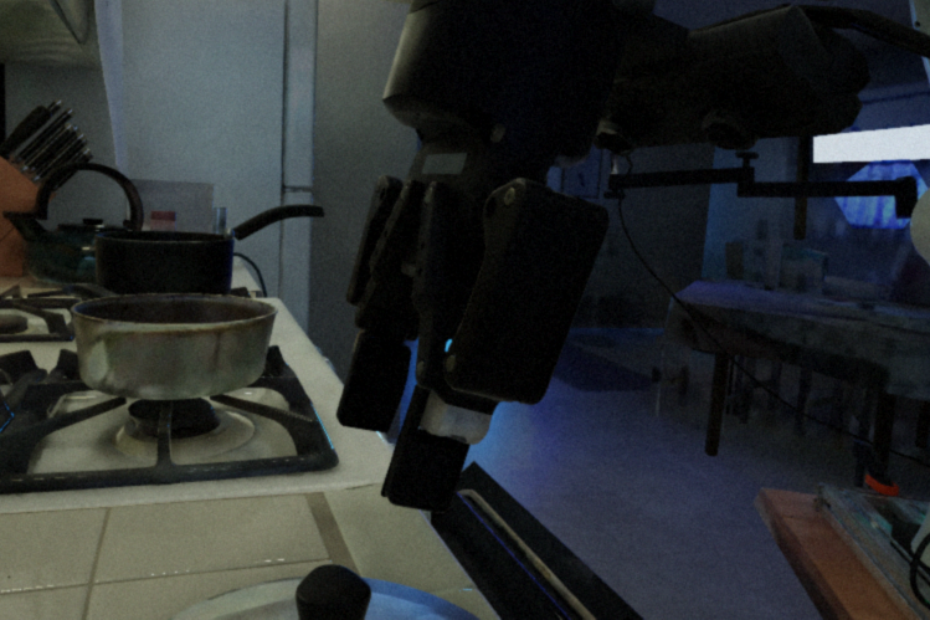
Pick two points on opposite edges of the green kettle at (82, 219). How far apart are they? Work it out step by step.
Real size ≈ 21.8 cm
Edge pixels: (26, 267), (130, 180)
Size in pixels = √((130 − 26)² + (267 − 180)²) = 136 px
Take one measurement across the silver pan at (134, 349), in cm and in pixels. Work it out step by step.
Real size ≈ 14.1 cm
Edge pixels: (75, 338), (266, 354)
Size in pixels = √((266 − 75)² + (354 − 338)²) = 192 px
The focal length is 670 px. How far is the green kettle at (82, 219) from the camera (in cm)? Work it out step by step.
Depth = focal length × real size ÷ size in pixels = 670 × 21.8 ÷ 136 = 107.4 cm
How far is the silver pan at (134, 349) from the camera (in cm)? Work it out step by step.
Depth = focal length × real size ÷ size in pixels = 670 × 14.1 ÷ 192 = 49.2 cm
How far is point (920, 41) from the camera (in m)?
0.202
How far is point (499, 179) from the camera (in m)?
0.197
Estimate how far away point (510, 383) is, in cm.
17.9
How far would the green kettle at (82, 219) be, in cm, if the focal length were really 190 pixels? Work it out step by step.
Depth = focal length × real size ÷ size in pixels = 190 × 21.8 ÷ 136 = 30.5 cm
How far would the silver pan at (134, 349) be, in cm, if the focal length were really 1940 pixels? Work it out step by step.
Depth = focal length × real size ÷ size in pixels = 1940 × 14.1 ÷ 192 = 142.5 cm
